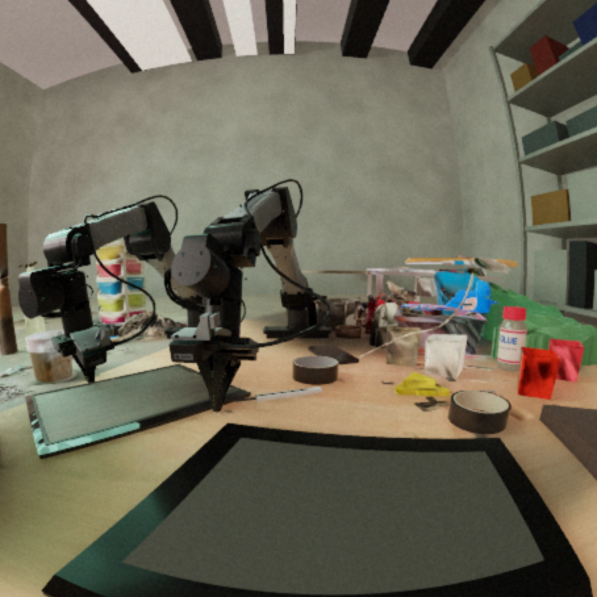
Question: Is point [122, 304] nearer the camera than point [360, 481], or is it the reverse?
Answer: point [360, 481]

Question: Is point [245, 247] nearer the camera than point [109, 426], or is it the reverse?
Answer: point [109, 426]

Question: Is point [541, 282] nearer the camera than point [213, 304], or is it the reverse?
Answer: point [213, 304]

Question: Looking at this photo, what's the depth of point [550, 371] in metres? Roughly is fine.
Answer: 0.43 m

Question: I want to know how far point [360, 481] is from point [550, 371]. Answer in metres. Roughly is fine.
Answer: 0.42 m

